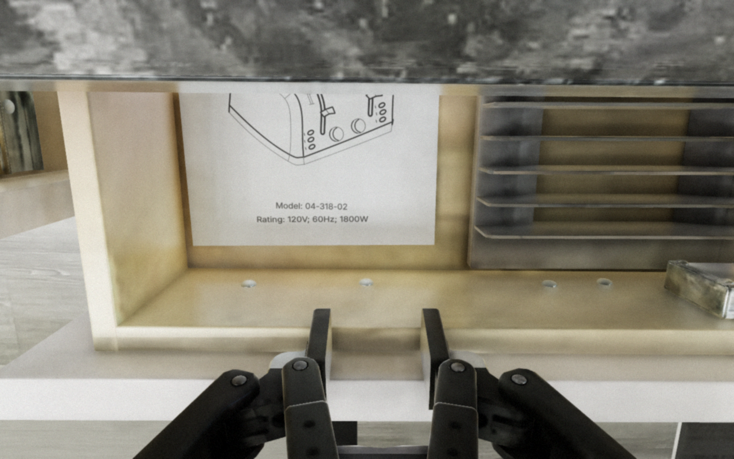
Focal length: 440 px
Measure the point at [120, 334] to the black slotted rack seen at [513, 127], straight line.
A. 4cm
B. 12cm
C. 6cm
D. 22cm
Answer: D.
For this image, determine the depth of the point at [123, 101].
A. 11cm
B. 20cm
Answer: B.
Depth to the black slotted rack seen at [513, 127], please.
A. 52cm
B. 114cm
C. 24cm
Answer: C.
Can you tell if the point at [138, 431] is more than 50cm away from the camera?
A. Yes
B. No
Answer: A.
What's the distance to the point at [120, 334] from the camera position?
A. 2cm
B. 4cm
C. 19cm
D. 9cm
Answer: C.
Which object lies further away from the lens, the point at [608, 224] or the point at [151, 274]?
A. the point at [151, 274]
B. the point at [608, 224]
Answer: B.
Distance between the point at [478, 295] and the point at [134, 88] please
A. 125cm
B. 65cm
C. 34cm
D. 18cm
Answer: D.
